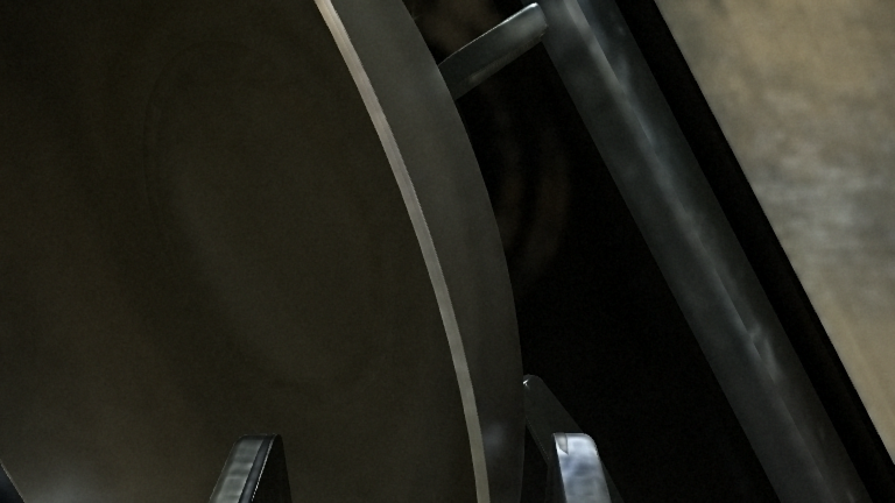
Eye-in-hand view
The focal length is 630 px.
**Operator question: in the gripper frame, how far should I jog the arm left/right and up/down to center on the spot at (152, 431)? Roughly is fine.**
5 in left and 4 in down

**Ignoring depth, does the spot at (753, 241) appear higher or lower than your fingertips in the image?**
higher

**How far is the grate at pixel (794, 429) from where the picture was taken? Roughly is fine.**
5 in

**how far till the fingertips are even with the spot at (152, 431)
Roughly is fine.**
5 in

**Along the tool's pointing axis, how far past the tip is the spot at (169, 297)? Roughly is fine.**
6 in

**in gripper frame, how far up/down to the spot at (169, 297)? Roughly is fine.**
2 in down

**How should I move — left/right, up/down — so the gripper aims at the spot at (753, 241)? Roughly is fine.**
3 in right and 1 in up

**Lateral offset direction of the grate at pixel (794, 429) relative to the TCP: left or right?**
right

